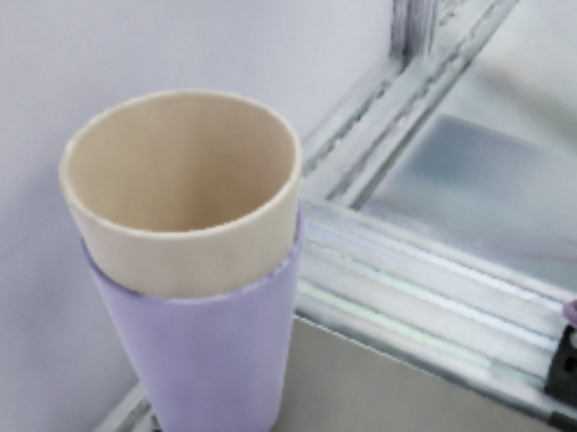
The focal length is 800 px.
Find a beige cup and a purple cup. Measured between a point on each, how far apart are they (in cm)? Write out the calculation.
Beige cup: at (147, 180), depth ≈ 34.0 cm
Purple cup: at (236, 340), depth ≈ 31.5 cm
Offset in the image plane ≈ 7.8 cm
Depth offset = 34.0 − 31.5 = 2.5 cm
Total distance = √(offset in the image plane² + depth offset²) = √(7.8² + 2.5²) = 8.2 cm
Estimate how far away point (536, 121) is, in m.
0.62
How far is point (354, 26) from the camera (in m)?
0.59
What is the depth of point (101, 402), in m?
0.45
